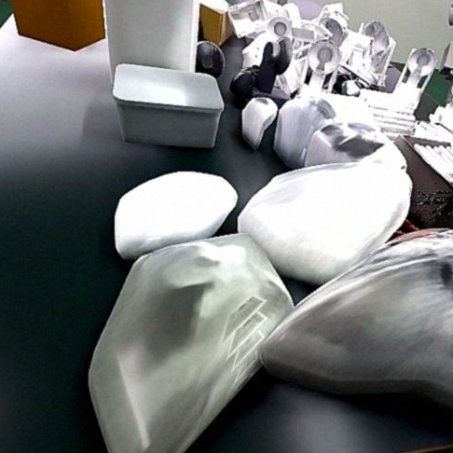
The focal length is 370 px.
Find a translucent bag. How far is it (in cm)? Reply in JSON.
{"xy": [168, 376], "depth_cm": 36.5}
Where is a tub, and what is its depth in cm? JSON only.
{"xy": [161, 119], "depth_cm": 71.2}
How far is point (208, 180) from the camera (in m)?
0.57
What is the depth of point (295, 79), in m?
1.05
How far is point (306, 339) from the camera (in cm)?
39.6
